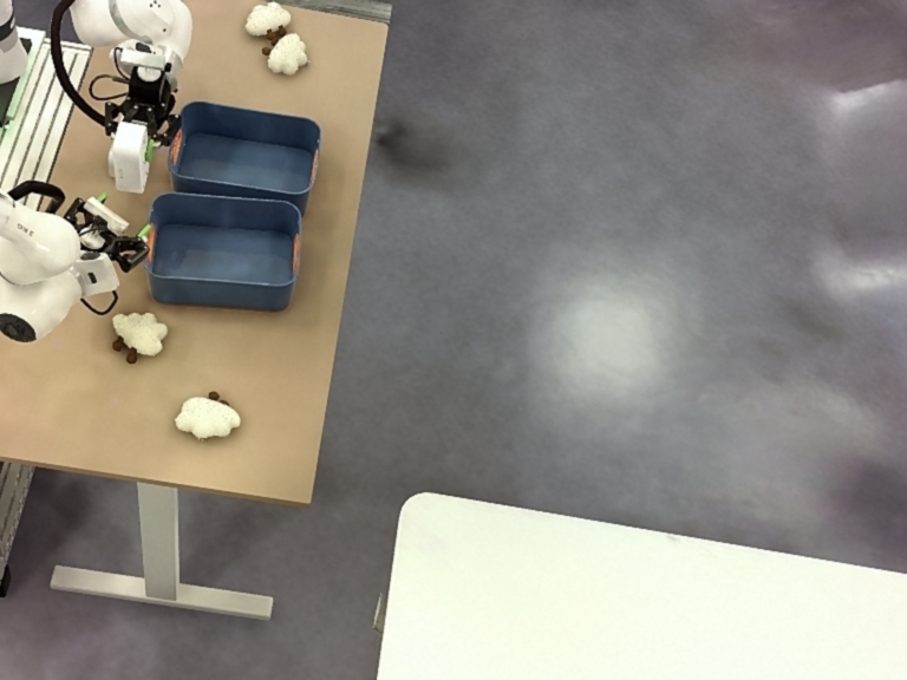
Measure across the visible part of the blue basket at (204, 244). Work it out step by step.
True size ~ 21.4 cm
Edge pixels: (218, 307), (226, 197)
Size in the image = sqrt((226 - 218)**2 + (307 - 197)**2) = 110 px
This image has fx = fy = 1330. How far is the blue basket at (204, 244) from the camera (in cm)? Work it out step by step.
Depth = focal length * true size / size in the image = 1330 * 21.4 / 110 = 258.7 cm
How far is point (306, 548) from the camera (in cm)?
319.2
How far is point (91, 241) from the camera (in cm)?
219.2
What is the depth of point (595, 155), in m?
4.049
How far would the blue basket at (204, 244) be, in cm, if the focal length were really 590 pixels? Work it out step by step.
Depth = focal length * true size / size in the image = 590 * 21.4 / 110 = 114.8 cm
